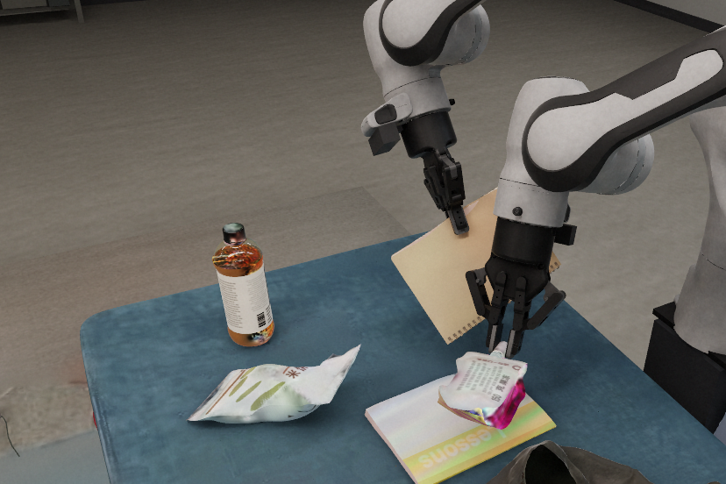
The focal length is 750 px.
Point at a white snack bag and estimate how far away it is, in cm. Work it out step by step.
Location: (271, 394)
Edges: (269, 363), (281, 421)
Apparent size = √((281 − 269)² + (421 − 363)²) = 59 px
Actual size ≈ 7.9 cm
Distance from the camera = focal length × actual size / apparent size = 750 × 7.9 / 59 = 100.4 cm
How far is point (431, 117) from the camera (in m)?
1.055
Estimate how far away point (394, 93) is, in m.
1.057
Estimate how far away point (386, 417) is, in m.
0.990
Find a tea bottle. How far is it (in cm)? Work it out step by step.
Location: (231, 264)
Edges: (221, 296), (268, 288)
Apparent size = √((268 − 221)² + (296 − 288)²) = 48 px
Actual size ≈ 6.5 cm
Distance from the camera = focal length × actual size / apparent size = 750 × 6.5 / 48 = 101.6 cm
